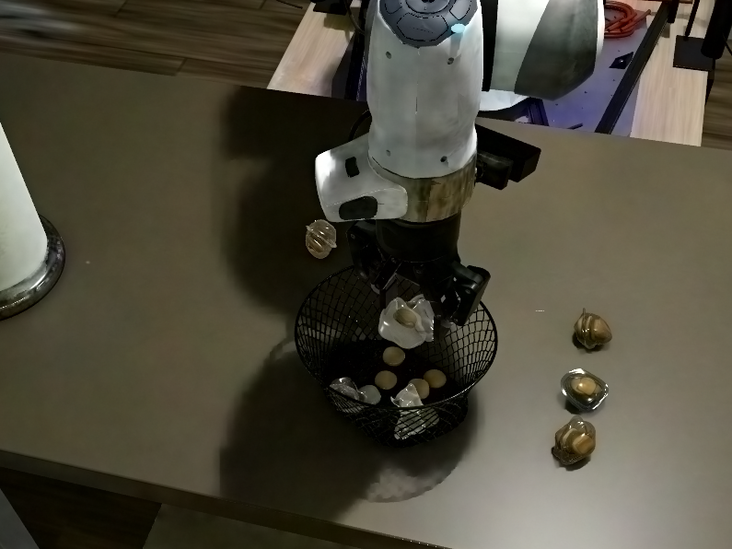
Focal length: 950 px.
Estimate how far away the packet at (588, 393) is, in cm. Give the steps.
True span ~ 4.6 cm
Endpoints: (568, 373), (600, 405)
Apparent span = sqrt((600 - 568)**2 + (405 - 373)**2) = 45 px
Distance = focal length * true span / apparent span = 950 * 4.6 / 45 = 97.1 cm
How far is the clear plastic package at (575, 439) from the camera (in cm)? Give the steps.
True span ~ 4.8 cm
Endpoints: (556, 456), (593, 425)
Apparent span = sqrt((593 - 556)**2 + (456 - 425)**2) = 48 px
Distance = focal length * true span / apparent span = 950 * 4.8 / 48 = 95.0 cm
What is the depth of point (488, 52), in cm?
73.4
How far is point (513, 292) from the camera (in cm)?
109.6
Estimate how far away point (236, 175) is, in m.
1.24
